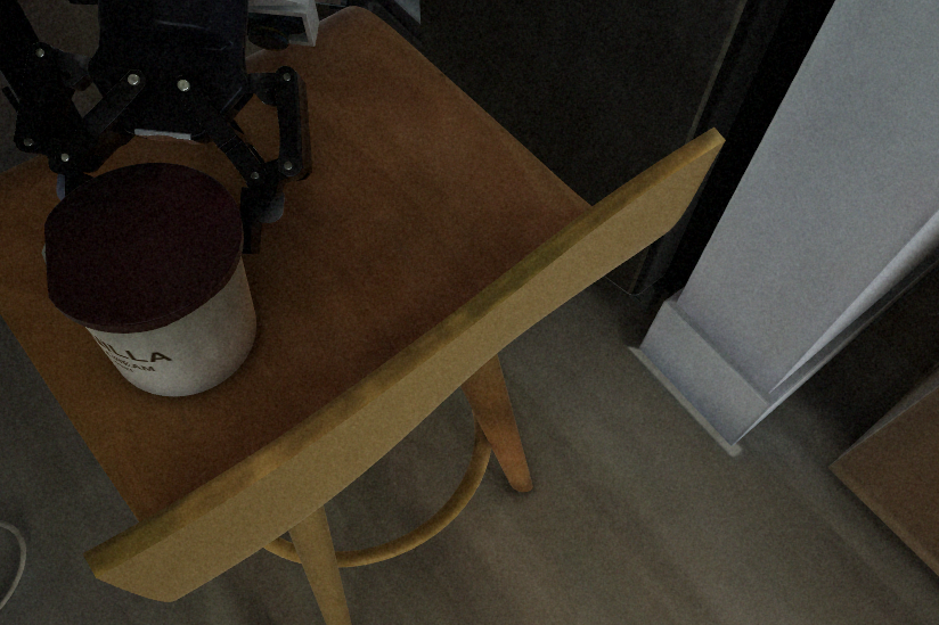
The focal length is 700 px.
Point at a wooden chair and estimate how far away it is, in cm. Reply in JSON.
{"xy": [427, 235], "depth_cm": 48.7}
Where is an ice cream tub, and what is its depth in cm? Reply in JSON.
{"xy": [213, 359], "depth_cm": 39.0}
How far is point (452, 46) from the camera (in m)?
1.06
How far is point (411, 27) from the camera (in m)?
1.37
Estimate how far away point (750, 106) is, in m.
0.83
